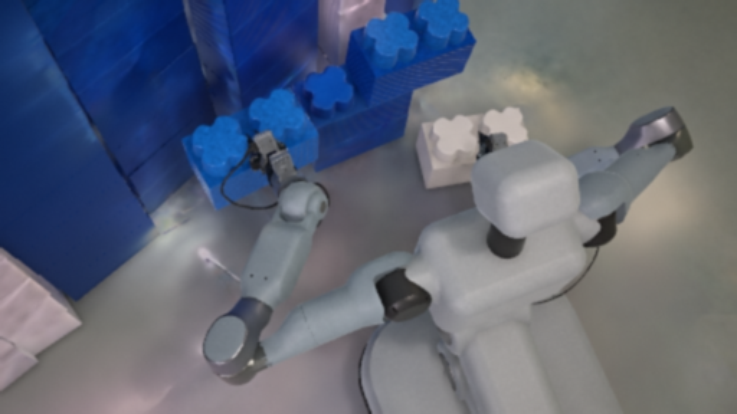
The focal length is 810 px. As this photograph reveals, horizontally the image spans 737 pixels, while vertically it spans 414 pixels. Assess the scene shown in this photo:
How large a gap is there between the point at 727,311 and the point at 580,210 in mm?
1040

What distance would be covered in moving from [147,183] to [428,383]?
917mm

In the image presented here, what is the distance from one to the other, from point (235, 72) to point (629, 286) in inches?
50.62

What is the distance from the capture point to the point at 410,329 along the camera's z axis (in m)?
2.02

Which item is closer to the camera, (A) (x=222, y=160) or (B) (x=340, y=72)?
(A) (x=222, y=160)

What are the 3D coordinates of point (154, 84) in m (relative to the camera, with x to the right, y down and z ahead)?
(-0.492, -0.283, 1.864)

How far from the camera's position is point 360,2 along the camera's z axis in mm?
2114

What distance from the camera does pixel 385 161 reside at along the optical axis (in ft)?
8.09

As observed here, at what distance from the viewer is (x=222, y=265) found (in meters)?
2.33

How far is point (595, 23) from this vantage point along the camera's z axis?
8.795 ft

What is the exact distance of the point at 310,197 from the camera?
1.69m

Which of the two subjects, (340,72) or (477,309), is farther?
(340,72)

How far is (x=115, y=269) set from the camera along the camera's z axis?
2.30 meters

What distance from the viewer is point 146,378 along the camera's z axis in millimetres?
2205

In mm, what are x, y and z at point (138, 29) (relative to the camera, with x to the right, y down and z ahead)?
(-471, -365, 1661)

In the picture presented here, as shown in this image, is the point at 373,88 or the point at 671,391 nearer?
the point at 373,88

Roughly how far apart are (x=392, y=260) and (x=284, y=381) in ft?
2.71
